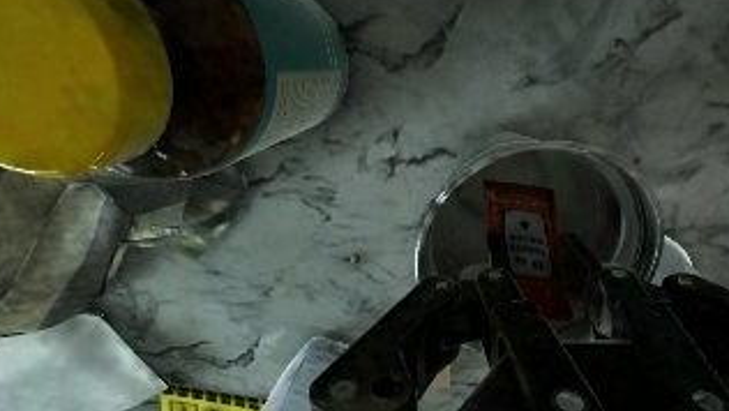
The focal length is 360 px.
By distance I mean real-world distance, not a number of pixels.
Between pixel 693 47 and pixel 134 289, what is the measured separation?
17.37 inches

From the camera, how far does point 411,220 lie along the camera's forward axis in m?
0.267

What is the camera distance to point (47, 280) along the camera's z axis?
0.989 ft

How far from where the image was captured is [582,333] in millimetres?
139

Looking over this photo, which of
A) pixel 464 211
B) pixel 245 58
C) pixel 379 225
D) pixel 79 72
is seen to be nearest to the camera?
pixel 79 72

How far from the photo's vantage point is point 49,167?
11.0 centimetres

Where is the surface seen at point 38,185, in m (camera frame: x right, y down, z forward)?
(-0.190, -0.010, 0.276)

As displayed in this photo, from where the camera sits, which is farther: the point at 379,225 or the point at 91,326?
the point at 91,326

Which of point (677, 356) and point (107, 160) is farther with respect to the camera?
point (107, 160)

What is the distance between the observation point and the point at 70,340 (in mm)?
356

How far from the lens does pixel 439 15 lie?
0.217 metres

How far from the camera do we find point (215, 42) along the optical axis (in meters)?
0.120

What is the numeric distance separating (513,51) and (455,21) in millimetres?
39

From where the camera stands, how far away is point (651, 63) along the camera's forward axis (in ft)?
0.641

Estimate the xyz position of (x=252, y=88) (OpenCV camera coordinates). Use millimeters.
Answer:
(-32, -36, 128)

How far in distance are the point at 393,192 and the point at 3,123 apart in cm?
18.9

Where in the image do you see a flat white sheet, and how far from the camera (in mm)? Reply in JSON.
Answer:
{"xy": [65, 372], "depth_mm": 369}

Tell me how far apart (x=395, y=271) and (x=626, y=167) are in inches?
7.80
